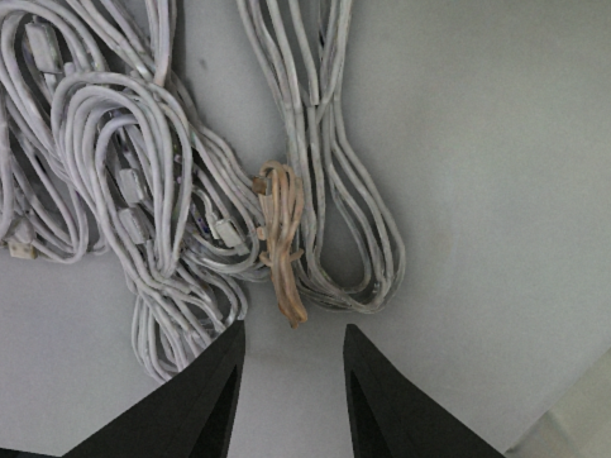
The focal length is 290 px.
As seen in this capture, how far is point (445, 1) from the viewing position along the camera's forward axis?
4.86 inches

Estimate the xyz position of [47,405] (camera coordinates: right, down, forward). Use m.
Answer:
(-0.205, 0.141, 0.222)

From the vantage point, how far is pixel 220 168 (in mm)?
135

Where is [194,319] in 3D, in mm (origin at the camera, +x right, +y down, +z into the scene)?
(-62, 51, 158)

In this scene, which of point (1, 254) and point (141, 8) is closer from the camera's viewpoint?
point (141, 8)

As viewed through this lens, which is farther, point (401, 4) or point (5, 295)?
point (5, 295)

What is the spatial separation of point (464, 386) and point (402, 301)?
9.9cm

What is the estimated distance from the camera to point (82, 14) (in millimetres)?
112

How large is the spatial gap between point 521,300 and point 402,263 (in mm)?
92

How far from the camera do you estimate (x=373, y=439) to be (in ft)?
0.264

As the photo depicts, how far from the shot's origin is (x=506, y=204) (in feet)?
0.522

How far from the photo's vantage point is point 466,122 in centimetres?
14.2

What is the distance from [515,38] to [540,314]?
163 mm

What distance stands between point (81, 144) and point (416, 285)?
0.185m

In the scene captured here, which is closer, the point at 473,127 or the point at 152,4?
the point at 152,4

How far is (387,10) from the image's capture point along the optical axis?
0.124 m

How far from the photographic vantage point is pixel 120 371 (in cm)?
20.7
